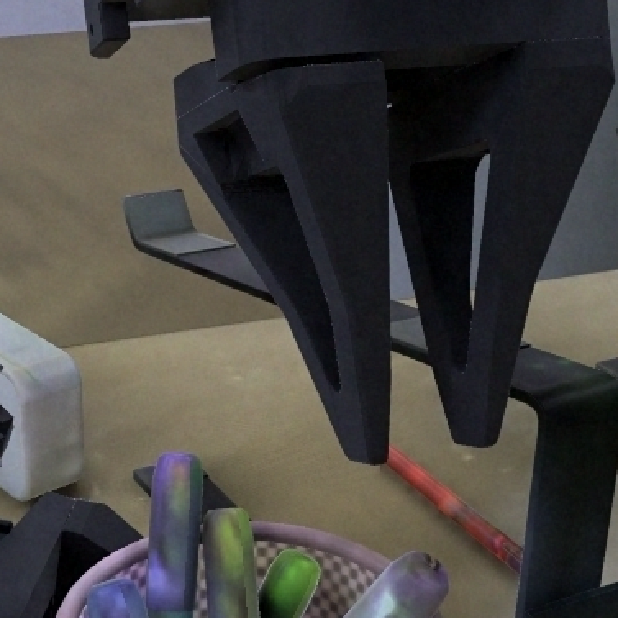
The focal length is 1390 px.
Input: Could you check which is nearer to the camera, the red pen at (441, 500) or the spot at pixel (169, 558)?
[A] the spot at pixel (169, 558)
[B] the red pen at (441, 500)
Output: A
Input: the camera and the spot at pixel (507, 379) less than 5 inches apart?
[A] Yes
[B] No
Output: B
Input: closest to cam between the spot at pixel (120, 418) and the spot at pixel (187, 225)?
[A] the spot at pixel (120, 418)
[B] the spot at pixel (187, 225)
Output: B
Input: How far away from the viewer does the spot at pixel (299, 395) sit?
[A] 25.1 inches
[B] 42.7 inches
Output: A
Input: Check whether the distance from the camera to the spot at pixel (376, 490) exceeds 10 inches.
[A] No
[B] Yes
Output: B
Input: For this image, is the spot at pixel (346, 330) less than 5.9 inches away from the camera?
[A] Yes
[B] No
Output: B
